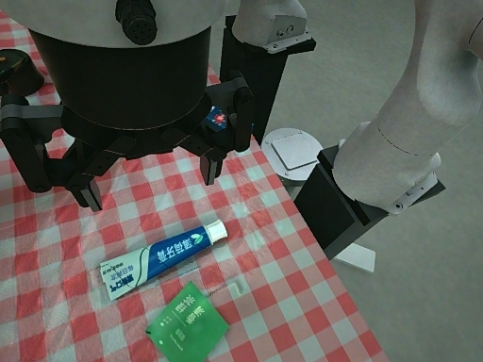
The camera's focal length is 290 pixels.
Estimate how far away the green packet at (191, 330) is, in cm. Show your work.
Actual span ≈ 8.6 cm
Edges: (166, 307), (212, 349)
Apparent span = √((212 - 166)² + (349 - 307)²) = 62 px
Distance = focal length · actual span / apparent span = 290 · 8.6 / 62 = 40.2 cm
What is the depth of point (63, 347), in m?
0.386
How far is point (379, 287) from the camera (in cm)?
123.6
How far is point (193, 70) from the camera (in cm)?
12.9
